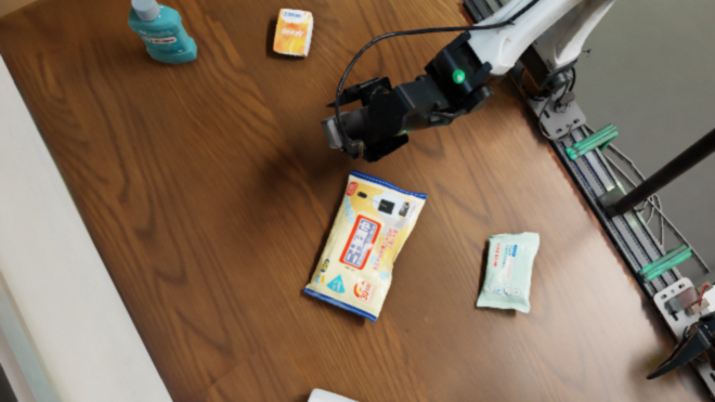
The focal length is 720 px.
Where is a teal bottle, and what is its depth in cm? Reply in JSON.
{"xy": [174, 49], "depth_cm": 117.0}
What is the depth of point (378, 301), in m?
1.12
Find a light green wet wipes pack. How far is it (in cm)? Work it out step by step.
Location: (517, 255)
Endpoints: (502, 308), (513, 234)
Size in pixels = √((513 - 502)² + (308 - 234)²) = 75 px
Physical size ≈ 12.4 cm
Depth = focal length × physical size / size in pixels = 720 × 12.4 / 75 = 119.0 cm
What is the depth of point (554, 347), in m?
1.15
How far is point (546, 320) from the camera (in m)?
1.16
